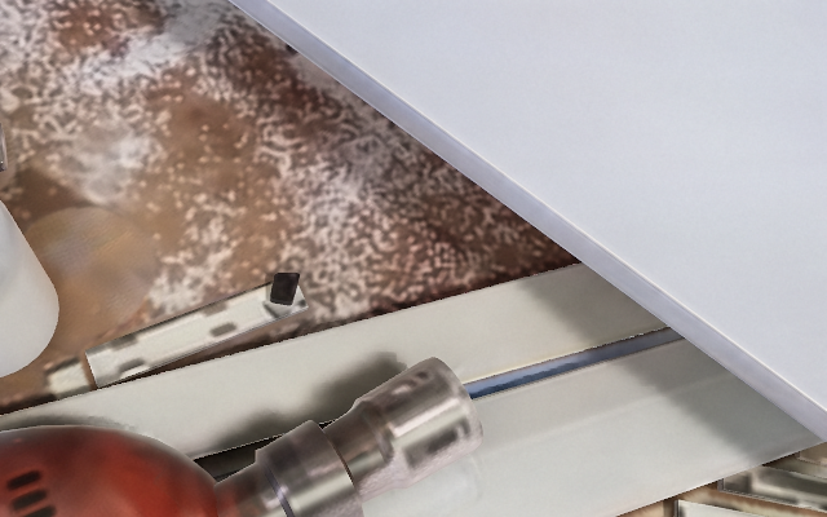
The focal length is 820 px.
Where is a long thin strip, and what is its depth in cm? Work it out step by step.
Position in the image: (772, 481)
Edges: (771, 501), (777, 469)
Span in the image = sqrt((777 - 771)**2 + (501 - 469)**2) = 33 px
Real span ~ 1.3 cm
Distance from the camera = focal length * real span / span in the image = 820 * 1.3 / 33 = 32.3 cm
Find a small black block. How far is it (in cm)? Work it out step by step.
Position in the image: (282, 296)
Edges: (281, 304), (287, 272)
Span in the image = sqrt((287 - 281)**2 + (304 - 272)**2) = 33 px
Real span ~ 1.3 cm
Distance from the camera = focal length * real span / span in the image = 820 * 1.3 / 33 = 32.3 cm
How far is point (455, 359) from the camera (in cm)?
32.6
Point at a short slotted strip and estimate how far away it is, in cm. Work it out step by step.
Position in the image: (194, 335)
Edges: (189, 311), (204, 350)
Span in the image = sqrt((204 - 189)**2 + (350 - 311)**2) = 42 px
Real span ~ 1.6 cm
Distance from the camera = focal length * real span / span in the image = 820 * 1.6 / 42 = 31.2 cm
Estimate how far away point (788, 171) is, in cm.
30.1
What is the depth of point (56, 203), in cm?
33.5
